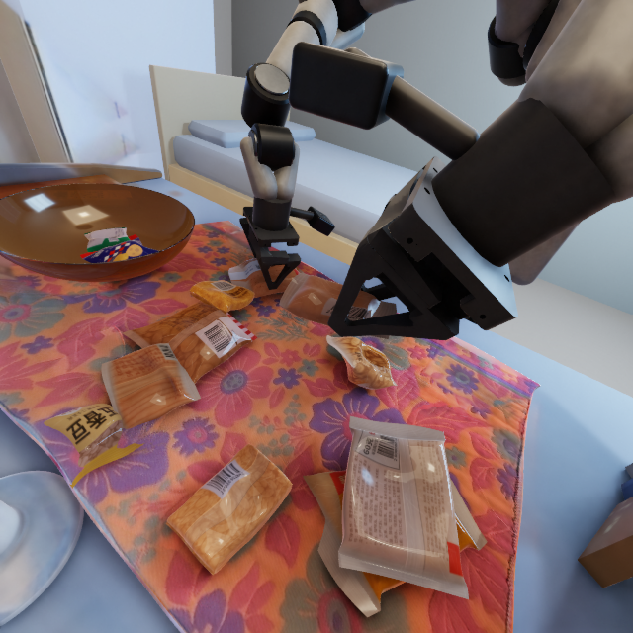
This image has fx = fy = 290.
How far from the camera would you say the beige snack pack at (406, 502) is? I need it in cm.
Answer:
Somewhere near 26.0 cm.
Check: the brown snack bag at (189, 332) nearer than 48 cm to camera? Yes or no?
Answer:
yes
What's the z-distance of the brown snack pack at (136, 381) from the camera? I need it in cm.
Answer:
32.6 cm, roughly.
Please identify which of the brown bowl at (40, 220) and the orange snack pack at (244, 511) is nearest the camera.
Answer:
The orange snack pack is nearer.
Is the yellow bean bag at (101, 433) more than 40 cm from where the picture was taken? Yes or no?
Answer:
no
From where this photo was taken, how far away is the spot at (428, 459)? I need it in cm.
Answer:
28.7 cm from the camera.
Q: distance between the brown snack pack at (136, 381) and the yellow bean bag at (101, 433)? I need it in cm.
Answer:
6.2 cm or so.
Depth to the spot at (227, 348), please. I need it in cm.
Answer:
About 38.1 cm.
